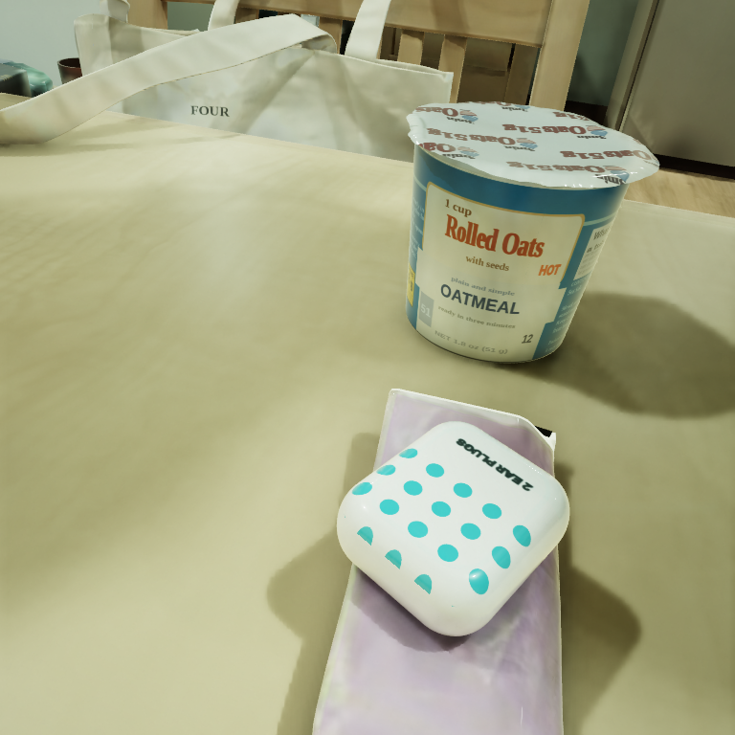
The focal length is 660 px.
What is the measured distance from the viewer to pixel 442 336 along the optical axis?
275 mm

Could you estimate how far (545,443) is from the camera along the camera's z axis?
8.46 inches

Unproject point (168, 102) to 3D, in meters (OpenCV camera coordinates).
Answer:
(-0.176, -0.234, 0.584)

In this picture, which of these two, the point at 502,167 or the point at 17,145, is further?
the point at 17,145

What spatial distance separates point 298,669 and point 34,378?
0.149 m

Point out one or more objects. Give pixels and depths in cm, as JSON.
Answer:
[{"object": "white case", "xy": [457, 484], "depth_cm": 16.0}]

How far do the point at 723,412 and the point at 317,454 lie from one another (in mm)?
164

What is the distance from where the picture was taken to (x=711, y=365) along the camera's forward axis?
0.951 feet

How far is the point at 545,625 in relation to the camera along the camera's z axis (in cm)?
16.1

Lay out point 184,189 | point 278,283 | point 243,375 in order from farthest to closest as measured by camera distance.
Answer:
1. point 184,189
2. point 278,283
3. point 243,375

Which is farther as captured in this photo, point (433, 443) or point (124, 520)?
point (124, 520)

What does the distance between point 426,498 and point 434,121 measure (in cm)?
16.8

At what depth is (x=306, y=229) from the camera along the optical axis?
0.366 metres

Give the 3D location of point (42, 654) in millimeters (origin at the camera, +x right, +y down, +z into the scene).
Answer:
(-78, 69, 158)

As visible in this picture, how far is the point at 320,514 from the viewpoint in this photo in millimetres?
201

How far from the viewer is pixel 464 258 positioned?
0.249 m

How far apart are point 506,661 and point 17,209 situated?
1.102 ft

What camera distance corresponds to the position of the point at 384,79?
531mm
